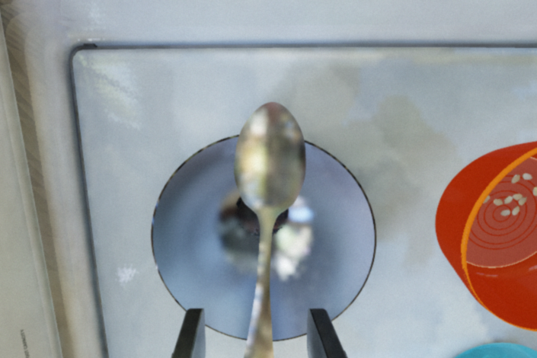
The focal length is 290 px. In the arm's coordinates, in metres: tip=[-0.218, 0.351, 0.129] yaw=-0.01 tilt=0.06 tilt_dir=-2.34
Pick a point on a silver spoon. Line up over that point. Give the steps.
Silver spoon: pixel (274, 138)
Where the gripper would land: (256, 227)
Error right in the picture: about 0.008 m
Error up in the picture: about 0.072 m
Picture right, in the arm's axes = (cos(yaw), sin(yaw)) = (cos(-0.01), sin(-0.01)) = (1.000, -0.010)
Picture up, in the arm's axes = (-sin(yaw), cos(yaw)) = (0.010, 1.000)
Move = error right * picture right + error up * picture up = 0.008 * (1.000, -0.010) + 0.072 * (0.010, 1.000) = (0.009, 0.072) m
Target = tip + move = (-0.218, 0.351) + (0.009, 0.072) = (-0.209, 0.423) m
Distance to move = sqrt(0.009^2 + 0.072^2) = 0.073 m
Already lined up (within 0.02 m)? 0.073 >= 0.02, so no
